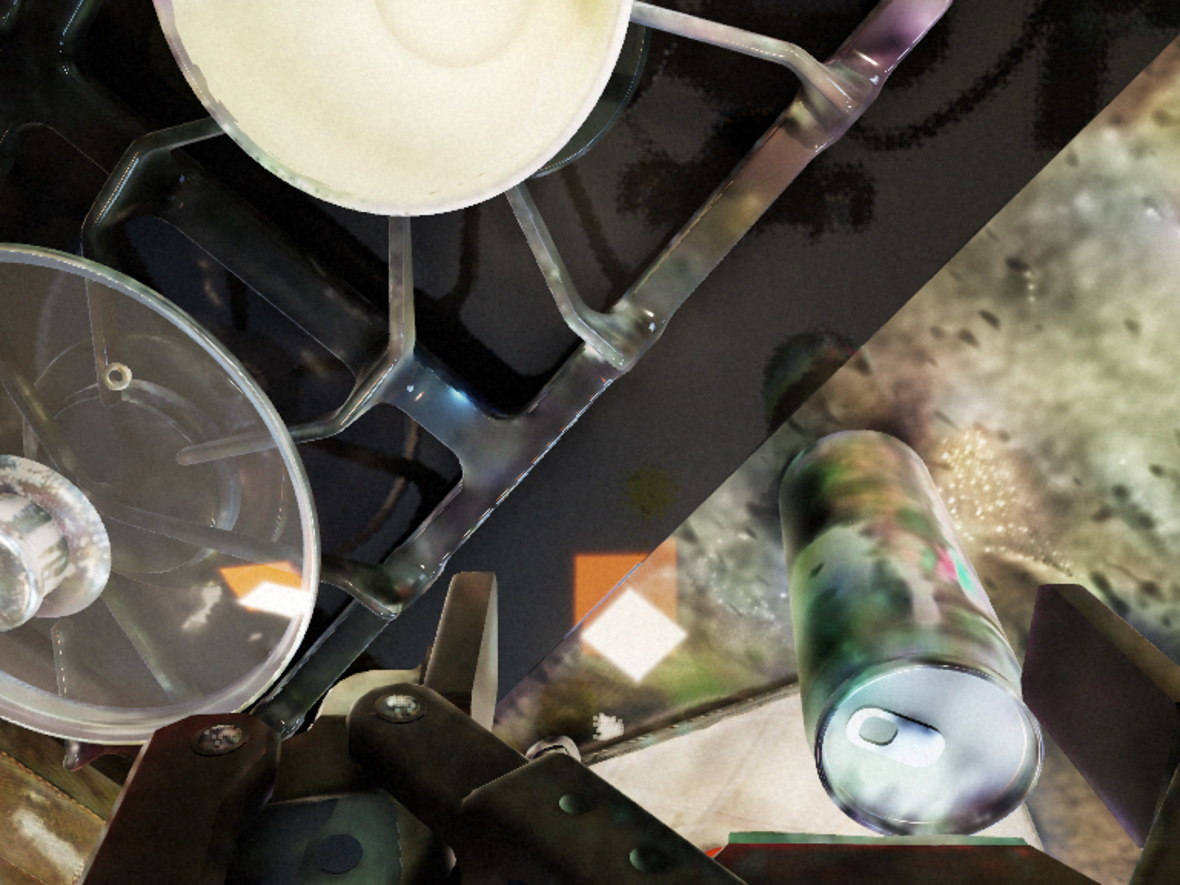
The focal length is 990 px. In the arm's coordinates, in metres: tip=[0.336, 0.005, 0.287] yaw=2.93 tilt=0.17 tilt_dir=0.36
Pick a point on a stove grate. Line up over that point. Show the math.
Stove grate: pixel (131, 155)
Going straight down, the gripper lands at: (736, 306)
Gap right in the image ≈ -0.193 m
Gap up in the image ≈ 0.052 m
Image right, in the arm's axes = (cos(yaw), sin(yaw)) = (cos(2.93), sin(2.93)) = (-0.978, 0.210)
Image up, in the arm's axes = (-sin(yaw), cos(yaw)) = (-0.210, -0.978)
Move = gap right × image right + gap up × image up = -0.193 × (-0.978, 0.210) + 0.052 × (-0.210, -0.978) = (0.178, -0.091) m
Target = tip + move = (0.336, 0.005) + (0.178, -0.091) = (0.514, -0.086) m
Distance to move = √(0.178² + (-0.091)²) = 0.200 m
Lined up already (within 0.02 m)? 0.200 ≥ 0.02, so no
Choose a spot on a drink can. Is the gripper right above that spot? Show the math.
Drink can: pixel (882, 619)
Going straight down, the gripper lands at: (736, 306)
Gap right in the image ≈ 0.039 m
Gap up in the image ≈ -0.045 m
Image right, in the arm's axes = (cos(yaw), sin(yaw)) = (cos(2.93), sin(2.93)) = (-0.978, 0.210)
Image up, in the arm's axes = (-sin(yaw), cos(yaw)) = (-0.210, -0.978)
Move = gap right × image right + gap up × image up = 0.039 × (-0.978, 0.210) + (-0.045) × (-0.210, -0.978) = (-0.029, 0.052) m
Target = tip + move = (0.336, 0.005) + (-0.029, 0.052) = (0.307, 0.057) m
Distance to move = √((-0.029)² + 0.052²) = 0.060 m
Lined up (within 0.02 m)? 0.060 ≥ 0.02, so no
